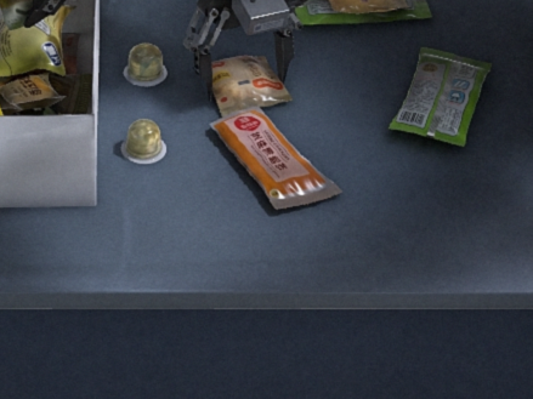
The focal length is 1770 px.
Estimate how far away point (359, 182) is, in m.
1.827
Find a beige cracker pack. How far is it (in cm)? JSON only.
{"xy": [265, 87], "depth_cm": 192.1}
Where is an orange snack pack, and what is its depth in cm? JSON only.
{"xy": [264, 140], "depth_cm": 185.5}
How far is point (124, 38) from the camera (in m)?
2.017
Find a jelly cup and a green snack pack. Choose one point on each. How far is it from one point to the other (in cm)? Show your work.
Jelly cup: pixel (153, 70), depth ≈ 194.4 cm
Green snack pack: pixel (425, 113), depth ≈ 187.5 cm
Gap in the image plane ≈ 28.8 cm
Depth gap = 194.4 − 187.5 = 6.9 cm
Straight-line distance = √(gap in the image plane² + depth gap²) = √(28.8² + 6.9²) = 29.6 cm
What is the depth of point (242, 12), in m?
1.826
